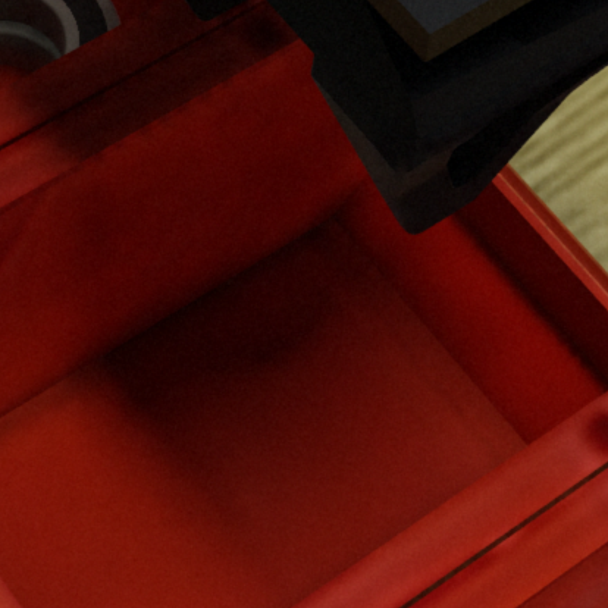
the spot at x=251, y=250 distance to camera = 46.3 cm.
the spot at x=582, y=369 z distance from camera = 44.6 cm.
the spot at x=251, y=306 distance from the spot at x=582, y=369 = 7.1 cm.
